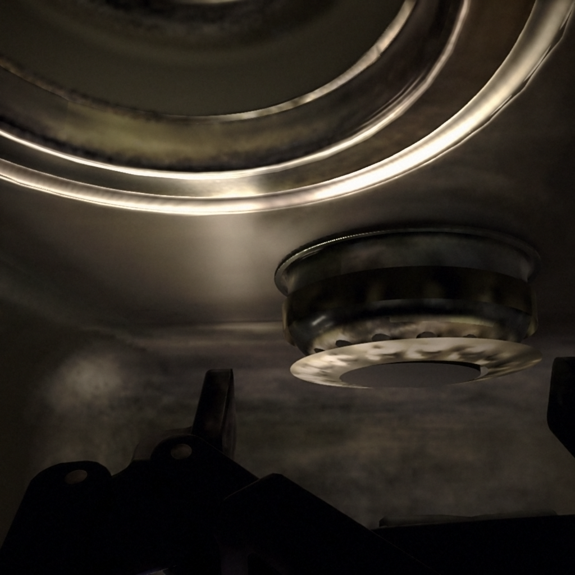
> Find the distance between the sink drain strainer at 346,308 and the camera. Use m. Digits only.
0.153
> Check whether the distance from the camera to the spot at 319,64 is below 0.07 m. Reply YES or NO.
NO.
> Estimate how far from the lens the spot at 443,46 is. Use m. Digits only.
0.091
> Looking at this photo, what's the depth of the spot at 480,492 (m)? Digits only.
0.244
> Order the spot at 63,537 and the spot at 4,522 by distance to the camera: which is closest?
spot at 63,537
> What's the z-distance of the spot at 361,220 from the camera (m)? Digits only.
0.148
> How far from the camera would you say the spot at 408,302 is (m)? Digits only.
0.147
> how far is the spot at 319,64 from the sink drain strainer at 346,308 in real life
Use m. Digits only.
0.062
